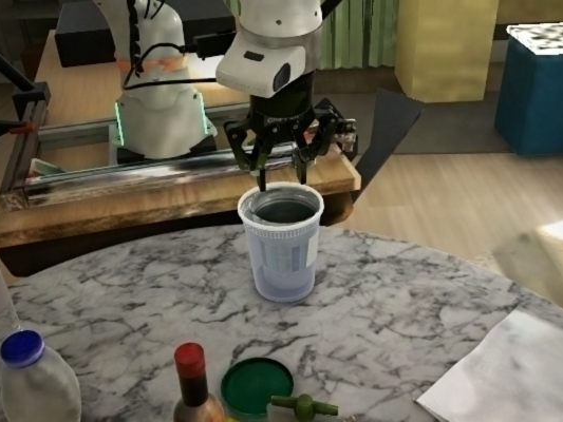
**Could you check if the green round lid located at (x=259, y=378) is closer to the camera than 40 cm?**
no

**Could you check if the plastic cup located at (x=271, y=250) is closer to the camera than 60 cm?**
no

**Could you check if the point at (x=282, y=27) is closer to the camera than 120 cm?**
yes

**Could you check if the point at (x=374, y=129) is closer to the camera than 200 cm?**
yes

